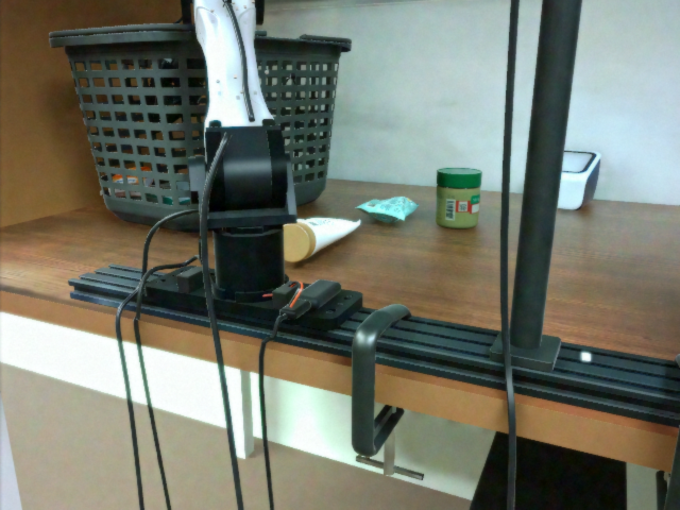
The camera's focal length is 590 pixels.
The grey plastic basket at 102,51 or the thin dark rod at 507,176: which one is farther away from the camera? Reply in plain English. The grey plastic basket lies farther out.
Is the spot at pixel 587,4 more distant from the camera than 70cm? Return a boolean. True
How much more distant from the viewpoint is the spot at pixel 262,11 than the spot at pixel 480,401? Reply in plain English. I'd say 23cm.
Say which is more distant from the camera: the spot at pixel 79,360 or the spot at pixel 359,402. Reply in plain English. Farther: the spot at pixel 79,360
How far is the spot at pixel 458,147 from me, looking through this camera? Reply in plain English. Somewhere near 120cm.
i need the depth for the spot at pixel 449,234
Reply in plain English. I'd estimate 87cm.
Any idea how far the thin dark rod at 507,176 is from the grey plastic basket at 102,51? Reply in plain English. My estimate is 63cm.
